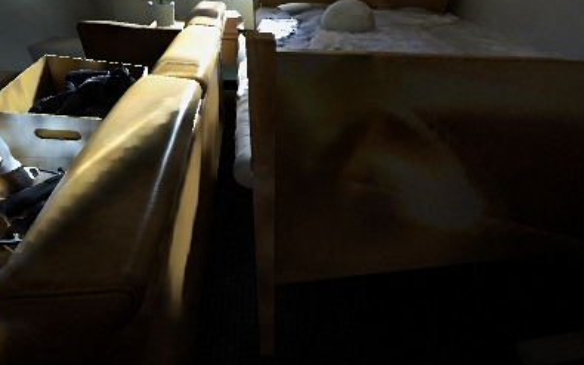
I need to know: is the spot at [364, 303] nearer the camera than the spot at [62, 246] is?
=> No.
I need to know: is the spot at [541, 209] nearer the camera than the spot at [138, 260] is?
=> No.
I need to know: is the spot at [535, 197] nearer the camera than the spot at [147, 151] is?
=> No.
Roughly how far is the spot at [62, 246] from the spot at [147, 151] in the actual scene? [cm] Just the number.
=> 18.8
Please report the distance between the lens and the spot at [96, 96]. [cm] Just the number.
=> 106.3
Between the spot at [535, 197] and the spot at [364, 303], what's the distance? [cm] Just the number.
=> 74.0
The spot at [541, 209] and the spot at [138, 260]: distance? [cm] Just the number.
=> 96.5
